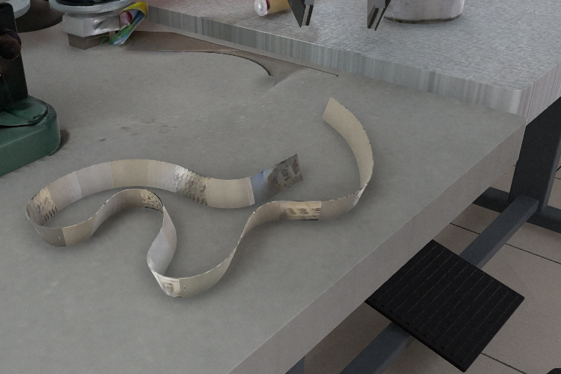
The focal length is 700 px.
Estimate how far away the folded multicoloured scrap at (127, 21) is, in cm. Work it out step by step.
Actual size ≈ 5.2 cm
Edges: (109, 41), (145, 2)
Size in pixels = √((145 - 109)² + (41 - 2)²) = 53 px
Depth = focal length × actual size / size in pixels = 700 × 5.2 / 53 = 68.7 cm
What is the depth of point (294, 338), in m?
0.327
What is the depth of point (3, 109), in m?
0.477
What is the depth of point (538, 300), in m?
1.446
